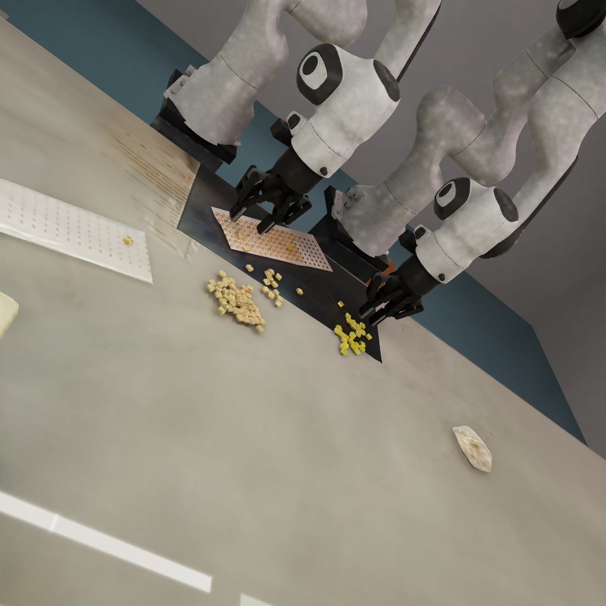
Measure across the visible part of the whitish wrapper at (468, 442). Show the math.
Physical size ≈ 10.3 cm
Edge pixels: (458, 426), (489, 472)
Size in the image = √((489 - 458)² + (472 - 426)²) = 55 px
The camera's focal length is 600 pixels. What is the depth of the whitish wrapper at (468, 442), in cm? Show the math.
Depth = focal length × physical size / size in the image = 600 × 10.3 / 55 = 112.4 cm
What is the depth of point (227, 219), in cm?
109.3
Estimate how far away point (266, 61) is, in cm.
113.4
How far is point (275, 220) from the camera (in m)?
1.062
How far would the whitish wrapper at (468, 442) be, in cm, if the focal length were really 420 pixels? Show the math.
Depth = focal length × physical size / size in the image = 420 × 10.3 / 55 = 78.7 cm
